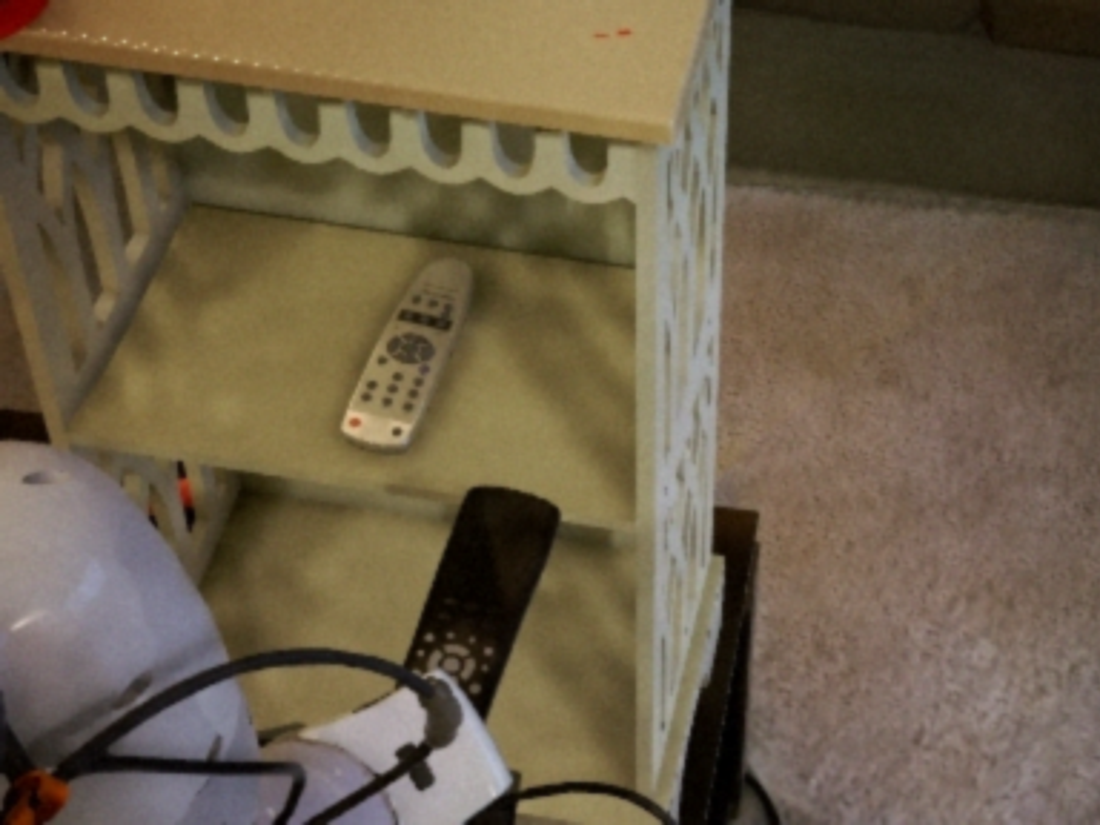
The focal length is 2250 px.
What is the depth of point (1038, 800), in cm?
219.0
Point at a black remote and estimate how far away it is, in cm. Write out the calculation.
Position in the image: (482, 602)
Endpoints: (432, 580), (526, 615)
Apparent span = √((526 − 432)² + (615 − 580)²) = 100 px
True span ≈ 5.6 cm
Depth = focal length × true span ÷ apparent span = 2250 × 5.6 ÷ 100 = 126.0 cm
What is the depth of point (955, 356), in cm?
259.7
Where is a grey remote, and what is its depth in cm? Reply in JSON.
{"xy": [382, 405], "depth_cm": 142.8}
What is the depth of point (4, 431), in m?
1.959
